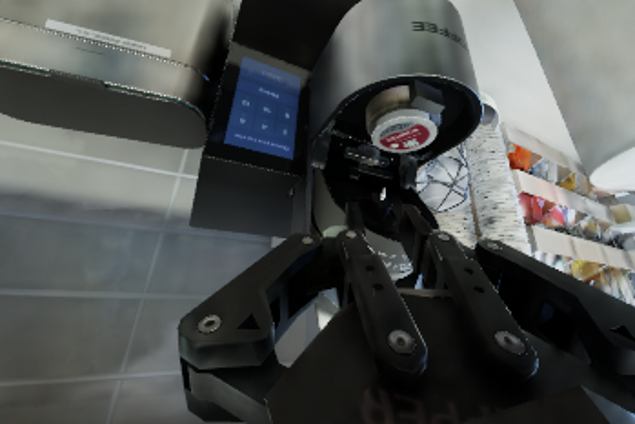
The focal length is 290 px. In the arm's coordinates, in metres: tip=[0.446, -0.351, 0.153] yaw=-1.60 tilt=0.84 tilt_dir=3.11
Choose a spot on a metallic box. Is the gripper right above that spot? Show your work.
Metallic box: pixel (82, 26)
Spot straight below the gripper: (370, 83)
Offset right in the image ~ -0.309 m
Offset up in the image ~ -0.073 m (measured parallel to the ground, though from here the point appears above the landing spot)
Image right, in the arm's axes = (cos(yaw), sin(yaw)) = (cos(-1.60), sin(-1.60)) = (-0.029, -1.000)
Image up, in the arm's axes = (-sin(yaw), cos(yaw)) = (1.000, -0.029)
Move = offset right * image right + offset up * image up = -0.309 * (-0.029, -1.000) + (-0.073) * (1.000, -0.029) = (-0.064, 0.311) m
New position = tip + move = (0.446, -0.351) + (-0.064, 0.311) = (0.382, -0.040) m
Distance to move = sqrt((-0.064)**2 + 0.311**2) = 0.318 m
Lined up (within 0.02 m)? 0.318 >= 0.02, so no
